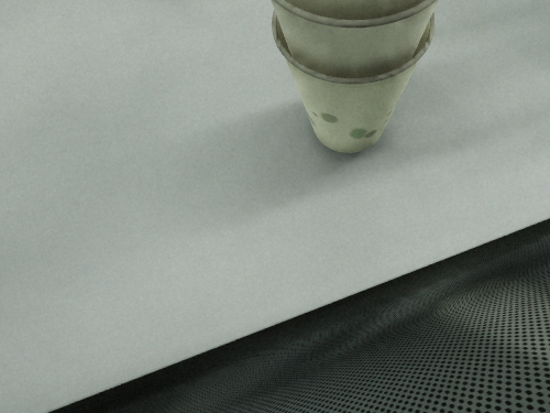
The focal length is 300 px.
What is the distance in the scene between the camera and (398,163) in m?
0.184

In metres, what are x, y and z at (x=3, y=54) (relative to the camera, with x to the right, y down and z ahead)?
(-0.219, -0.130, 0.288)

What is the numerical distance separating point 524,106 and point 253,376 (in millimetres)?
280

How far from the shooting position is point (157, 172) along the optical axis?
22.1 cm

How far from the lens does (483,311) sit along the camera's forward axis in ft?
0.457

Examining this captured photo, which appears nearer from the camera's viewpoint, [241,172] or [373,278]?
[373,278]

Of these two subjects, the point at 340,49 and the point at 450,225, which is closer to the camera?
the point at 340,49

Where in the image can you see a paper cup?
(353, 122)

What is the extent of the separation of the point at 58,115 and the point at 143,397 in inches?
9.87

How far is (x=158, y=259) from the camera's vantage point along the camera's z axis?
201 mm

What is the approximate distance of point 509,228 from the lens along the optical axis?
0.512ft

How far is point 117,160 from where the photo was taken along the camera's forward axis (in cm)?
23.1

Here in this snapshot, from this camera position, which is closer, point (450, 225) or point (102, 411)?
point (450, 225)

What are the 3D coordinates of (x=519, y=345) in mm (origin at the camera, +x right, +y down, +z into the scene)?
(92, 52, 98)

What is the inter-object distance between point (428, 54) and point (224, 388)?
0.295 meters

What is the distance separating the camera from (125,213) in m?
0.216

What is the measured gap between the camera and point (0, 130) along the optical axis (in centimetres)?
26.0

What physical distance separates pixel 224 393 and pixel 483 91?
28.1 cm
